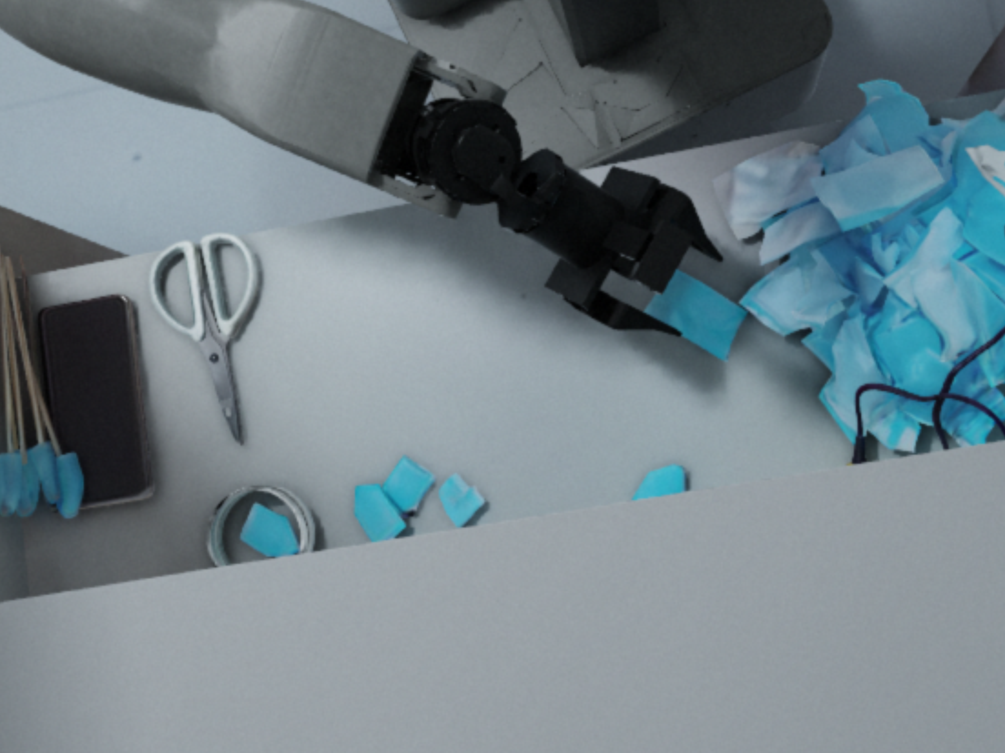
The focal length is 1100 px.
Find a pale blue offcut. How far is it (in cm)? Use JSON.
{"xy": [785, 170], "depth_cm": 88.8}
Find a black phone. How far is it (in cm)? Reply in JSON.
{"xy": [104, 328], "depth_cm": 93.1}
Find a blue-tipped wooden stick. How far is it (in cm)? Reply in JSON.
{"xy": [8, 495], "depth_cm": 89.5}
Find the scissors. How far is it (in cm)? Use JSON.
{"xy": [217, 342], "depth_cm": 92.2}
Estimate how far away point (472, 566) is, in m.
0.531
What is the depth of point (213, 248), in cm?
93.3
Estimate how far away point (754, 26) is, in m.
1.395
